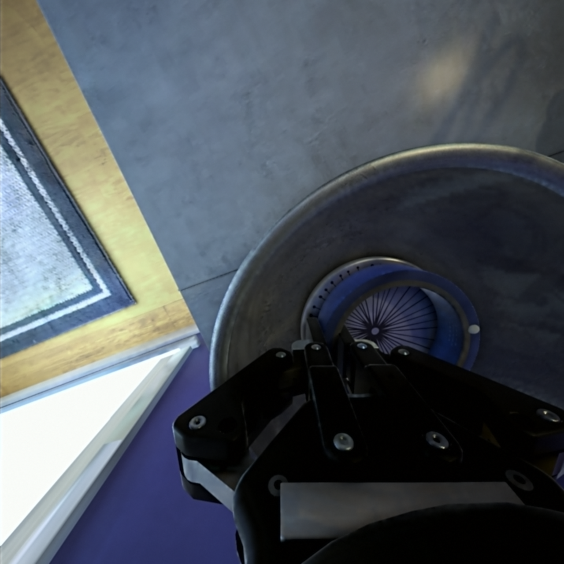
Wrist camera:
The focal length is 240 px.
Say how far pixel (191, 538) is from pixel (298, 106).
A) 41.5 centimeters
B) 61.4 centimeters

A) 41.5 centimeters

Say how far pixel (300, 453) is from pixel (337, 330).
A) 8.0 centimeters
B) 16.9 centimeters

A) 8.0 centimeters

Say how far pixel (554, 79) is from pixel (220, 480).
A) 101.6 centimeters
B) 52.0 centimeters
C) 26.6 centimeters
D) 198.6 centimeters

C) 26.6 centimeters

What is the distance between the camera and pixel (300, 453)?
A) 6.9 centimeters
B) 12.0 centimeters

A) 6.9 centimeters

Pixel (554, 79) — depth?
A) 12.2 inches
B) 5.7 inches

B) 5.7 inches

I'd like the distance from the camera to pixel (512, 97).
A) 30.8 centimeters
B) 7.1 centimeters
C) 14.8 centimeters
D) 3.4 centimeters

C) 14.8 centimeters

